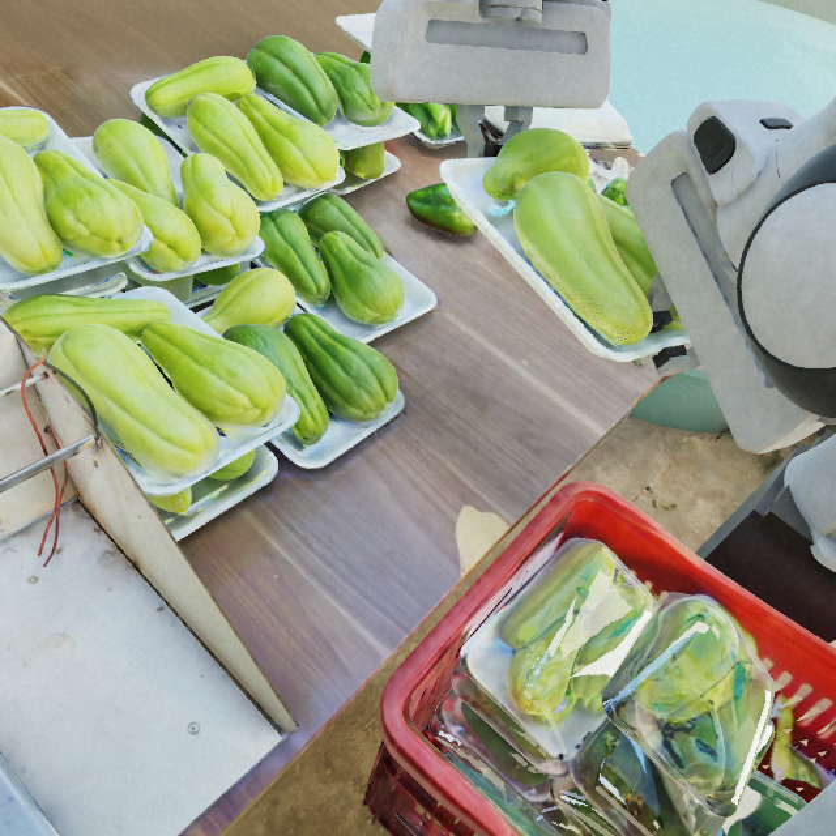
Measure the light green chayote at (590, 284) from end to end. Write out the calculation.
Real span: about 13.2 cm
Endpoints: (537, 175), (619, 344)
Span in the image = sqrt((619 - 537)^2 + (344 - 175)^2) = 188 px
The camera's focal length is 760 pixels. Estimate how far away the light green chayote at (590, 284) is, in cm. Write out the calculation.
Distance = focal length * real span / span in the image = 760 * 13.2 / 188 = 53.4 cm
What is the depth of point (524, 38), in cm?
57.9
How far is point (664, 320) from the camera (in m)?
0.52
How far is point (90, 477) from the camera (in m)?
0.54
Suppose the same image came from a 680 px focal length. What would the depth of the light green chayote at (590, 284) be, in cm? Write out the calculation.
Distance = focal length * real span / span in the image = 680 * 13.2 / 188 = 47.7 cm
